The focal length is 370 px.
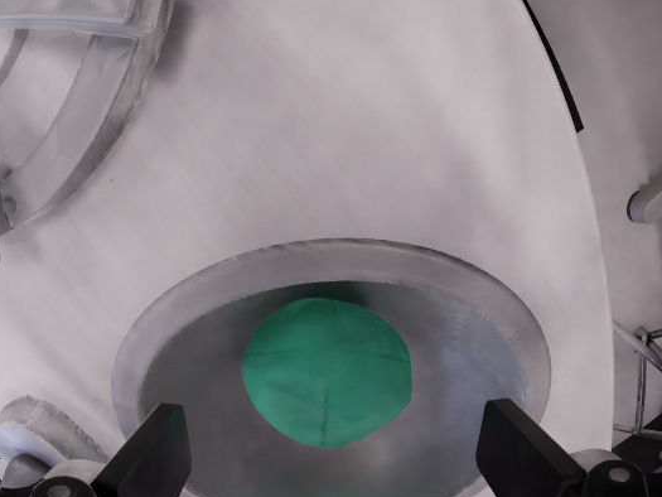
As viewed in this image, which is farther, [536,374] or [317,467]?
[317,467]

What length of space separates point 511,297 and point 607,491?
6.5 centimetres

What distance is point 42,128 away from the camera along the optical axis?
0.073 m

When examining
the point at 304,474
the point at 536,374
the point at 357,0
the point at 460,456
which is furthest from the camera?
the point at 304,474

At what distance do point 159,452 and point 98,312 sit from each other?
0.051 metres

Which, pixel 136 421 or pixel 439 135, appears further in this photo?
pixel 136 421

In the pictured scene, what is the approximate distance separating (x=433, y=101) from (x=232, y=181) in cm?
5.0

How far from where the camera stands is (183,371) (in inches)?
5.62

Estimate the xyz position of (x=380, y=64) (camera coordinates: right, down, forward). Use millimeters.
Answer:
(11, -41, 76)

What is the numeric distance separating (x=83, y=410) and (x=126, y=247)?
7.9cm

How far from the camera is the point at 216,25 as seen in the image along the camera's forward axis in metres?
0.070

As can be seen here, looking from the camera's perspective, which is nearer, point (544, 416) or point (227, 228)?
point (227, 228)

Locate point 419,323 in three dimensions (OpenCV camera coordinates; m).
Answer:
(0.040, 0.034, 0.162)

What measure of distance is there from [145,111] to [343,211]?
5.4 centimetres

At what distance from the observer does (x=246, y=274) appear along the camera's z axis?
0.092 meters

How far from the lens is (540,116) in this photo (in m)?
0.081

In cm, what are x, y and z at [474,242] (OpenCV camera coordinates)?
(3.8, -0.1, 9.3)

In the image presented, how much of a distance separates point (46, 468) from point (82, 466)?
0.094 meters

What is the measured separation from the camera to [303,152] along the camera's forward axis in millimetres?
83

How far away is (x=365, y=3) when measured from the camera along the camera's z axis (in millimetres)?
70

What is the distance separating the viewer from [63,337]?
100mm

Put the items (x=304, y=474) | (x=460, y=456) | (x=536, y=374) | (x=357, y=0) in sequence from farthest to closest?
1. (x=304, y=474)
2. (x=460, y=456)
3. (x=536, y=374)
4. (x=357, y=0)

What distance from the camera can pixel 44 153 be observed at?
6.7 cm
